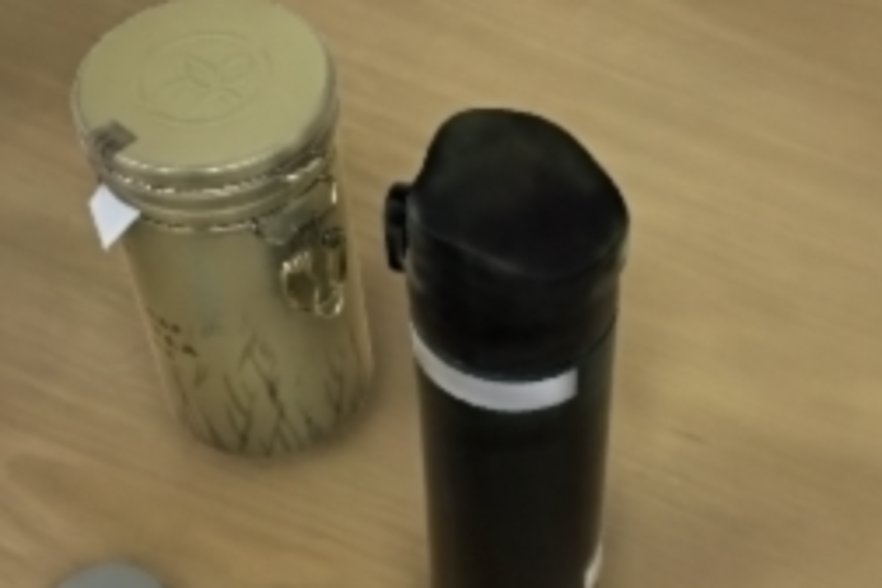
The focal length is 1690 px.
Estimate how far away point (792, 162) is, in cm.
78.5
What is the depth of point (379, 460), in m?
0.693
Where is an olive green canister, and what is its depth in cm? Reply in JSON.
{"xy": [292, 355], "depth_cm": 64.8}
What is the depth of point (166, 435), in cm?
70.5
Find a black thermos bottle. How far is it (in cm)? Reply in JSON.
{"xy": [530, 432], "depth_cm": 51.4}
